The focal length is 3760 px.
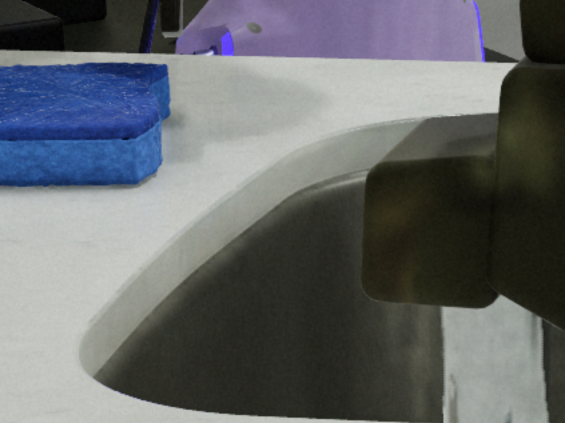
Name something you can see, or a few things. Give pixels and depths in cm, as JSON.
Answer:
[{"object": "blue sponge", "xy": [60, 110], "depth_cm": 143.1}]

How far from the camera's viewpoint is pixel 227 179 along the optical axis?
1.421 metres

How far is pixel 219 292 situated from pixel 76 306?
13.8 cm

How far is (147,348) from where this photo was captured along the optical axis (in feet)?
4.274

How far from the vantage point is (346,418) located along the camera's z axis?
4.951 ft

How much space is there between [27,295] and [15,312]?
0.021 meters

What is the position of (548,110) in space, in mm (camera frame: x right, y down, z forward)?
(34, -13, 484)

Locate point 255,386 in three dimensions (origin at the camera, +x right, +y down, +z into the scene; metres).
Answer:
(-0.010, 0.066, 1.423)

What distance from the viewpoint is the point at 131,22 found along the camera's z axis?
260.4 centimetres

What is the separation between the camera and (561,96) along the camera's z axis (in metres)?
0.483

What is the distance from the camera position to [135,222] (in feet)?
4.471

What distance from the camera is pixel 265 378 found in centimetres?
143.4

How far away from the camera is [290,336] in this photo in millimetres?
1464
